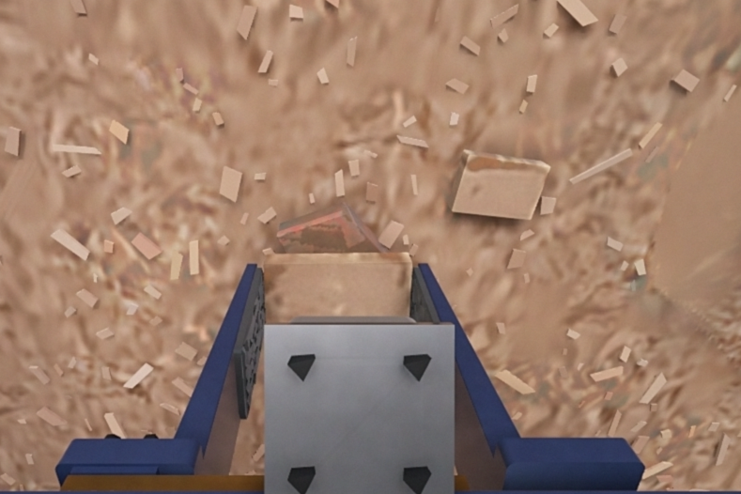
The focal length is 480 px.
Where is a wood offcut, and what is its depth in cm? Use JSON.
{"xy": [482, 185], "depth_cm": 18.9}
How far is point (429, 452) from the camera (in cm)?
6.8
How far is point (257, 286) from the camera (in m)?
0.164
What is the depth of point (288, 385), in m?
0.068
